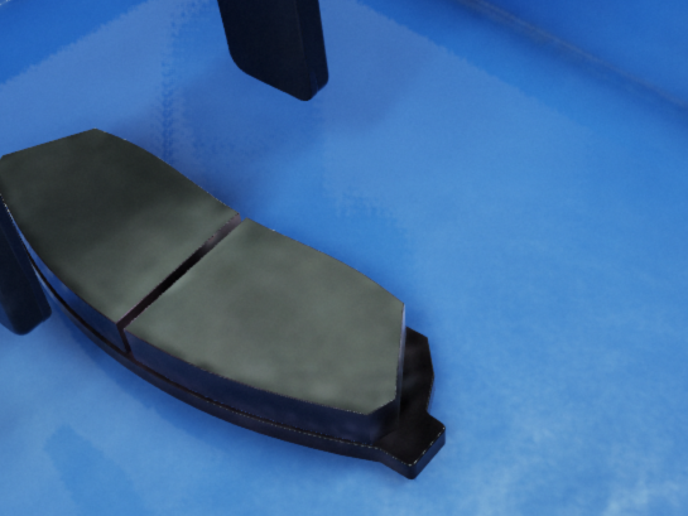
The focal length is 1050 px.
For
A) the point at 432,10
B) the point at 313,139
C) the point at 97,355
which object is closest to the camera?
the point at 97,355

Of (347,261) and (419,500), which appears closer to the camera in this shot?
(419,500)

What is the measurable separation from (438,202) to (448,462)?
6.2 cm

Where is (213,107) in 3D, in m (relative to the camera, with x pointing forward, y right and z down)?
(0.246, -0.030, -0.035)

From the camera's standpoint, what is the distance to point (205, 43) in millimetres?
263

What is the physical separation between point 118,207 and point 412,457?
0.253 ft

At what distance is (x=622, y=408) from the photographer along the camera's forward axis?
18.5cm

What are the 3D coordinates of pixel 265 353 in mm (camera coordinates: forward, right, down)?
(181, -13, 16)

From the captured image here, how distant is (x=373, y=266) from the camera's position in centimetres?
21.0

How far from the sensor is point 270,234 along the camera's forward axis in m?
0.199

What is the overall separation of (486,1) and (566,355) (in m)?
0.106

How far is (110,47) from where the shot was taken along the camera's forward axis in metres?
0.265

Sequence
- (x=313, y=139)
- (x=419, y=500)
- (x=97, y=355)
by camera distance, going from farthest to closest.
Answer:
(x=313, y=139) → (x=97, y=355) → (x=419, y=500)

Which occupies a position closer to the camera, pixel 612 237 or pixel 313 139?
pixel 612 237

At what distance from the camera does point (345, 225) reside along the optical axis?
0.717ft

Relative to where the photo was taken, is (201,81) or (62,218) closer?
(62,218)

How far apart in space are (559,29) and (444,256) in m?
0.072

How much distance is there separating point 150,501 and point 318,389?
0.035 meters

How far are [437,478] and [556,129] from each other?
3.56 inches

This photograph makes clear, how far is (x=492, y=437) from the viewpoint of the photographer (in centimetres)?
18.3

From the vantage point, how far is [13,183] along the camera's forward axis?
214mm

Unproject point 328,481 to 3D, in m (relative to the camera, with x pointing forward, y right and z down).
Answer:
(0.180, -0.003, 0.038)

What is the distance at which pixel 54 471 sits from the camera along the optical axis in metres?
0.185
